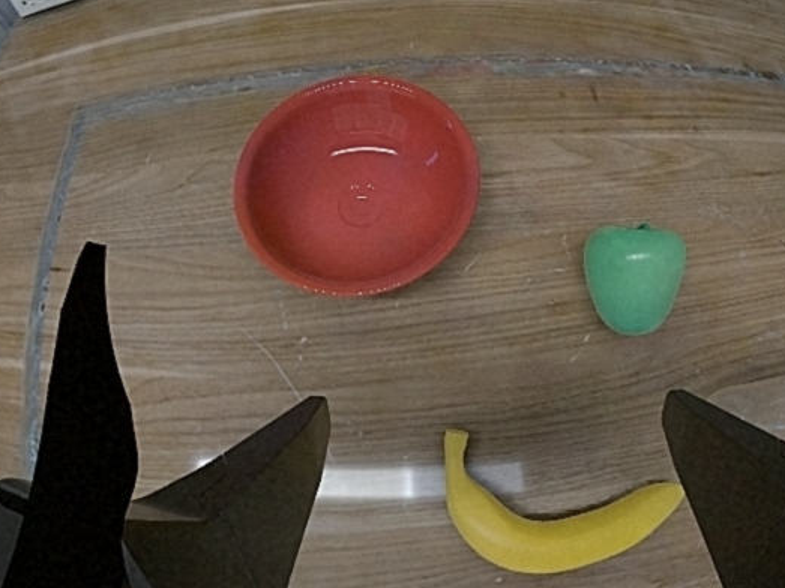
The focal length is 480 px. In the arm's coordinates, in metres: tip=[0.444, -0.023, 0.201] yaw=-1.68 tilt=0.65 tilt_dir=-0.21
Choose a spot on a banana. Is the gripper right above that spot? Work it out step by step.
Banana: pixel (484, 534)
Spot straight below the gripper: (451, 419)
Error right in the picture ≈ 0.017 m
Error up in the picture ≈ -0.072 m
Picture right, in the arm's axes = (cos(yaw), sin(yaw)) = (cos(-1.68), sin(-1.68)) = (-0.109, -0.994)
Picture up, in the arm's axes = (-sin(yaw), cos(yaw)) = (0.994, -0.109)
Move = error right × picture right + error up × picture up = 0.017 × (-0.109, -0.994) + (-0.072) × (0.994, -0.109) = (-0.073, -0.009) m
New position = tip + move = (0.444, -0.023) + (-0.073, -0.009) = (0.371, -0.032) m
Length of the move = √((-0.073)² + (-0.009)²) = 0.074 m
Lined up (within 0.02 m)? 0.074 ≥ 0.02, so no
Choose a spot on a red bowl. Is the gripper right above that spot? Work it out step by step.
Red bowl: pixel (335, 215)
Spot straight below the gripper: (451, 419)
Error right in the picture ≈ -0.085 m
Error up in the picture ≈ 0.140 m
Picture right, in the arm's axes = (cos(yaw), sin(yaw)) = (cos(-1.68), sin(-1.68)) = (-0.109, -0.994)
Picture up, in the arm's axes = (-sin(yaw), cos(yaw)) = (0.994, -0.109)
Move = error right × picture right + error up × picture up = -0.085 × (-0.109, -0.994) + 0.140 × (0.994, -0.109) = (0.148, 0.069) m
New position = tip + move = (0.444, -0.023) + (0.148, 0.069) = (0.592, 0.046) m
Length of the move = √(0.148² + 0.069²) = 0.163 m
Lined up (within 0.02 m)? 0.163 ≥ 0.02, so no
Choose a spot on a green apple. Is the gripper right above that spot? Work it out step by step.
Green apple: pixel (653, 267)
Spot straight below the gripper: (451, 419)
Error right in the picture ≈ 0.118 m
Error up in the picture ≈ 0.084 m
Picture right, in the arm's axes = (cos(yaw), sin(yaw)) = (cos(-1.68), sin(-1.68)) = (-0.109, -0.994)
Picture up, in the arm's axes = (-sin(yaw), cos(yaw)) = (0.994, -0.109)
Move = error right × picture right + error up × picture up = 0.118 × (-0.109, -0.994) + 0.084 × (0.994, -0.109) = (0.071, -0.126) m
New position = tip + move = (0.444, -0.023) + (0.071, -0.126) = (0.515, -0.149) m
Length of the move = √(0.071² + (-0.126)²) = 0.145 m
Lined up (within 0.02 m)? 0.145 ≥ 0.02, so no
